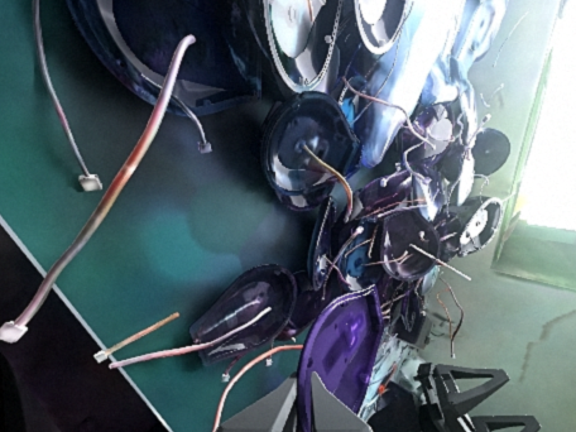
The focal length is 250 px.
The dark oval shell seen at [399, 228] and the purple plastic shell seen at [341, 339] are 9.7 inches apart.
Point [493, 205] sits 15.7 inches from the camera.
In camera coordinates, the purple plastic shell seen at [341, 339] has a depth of 7.2 inches.
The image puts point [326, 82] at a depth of 10.5 inches.
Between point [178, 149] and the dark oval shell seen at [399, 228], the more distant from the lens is the dark oval shell seen at [399, 228].
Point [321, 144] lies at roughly 10.6 inches from the camera.
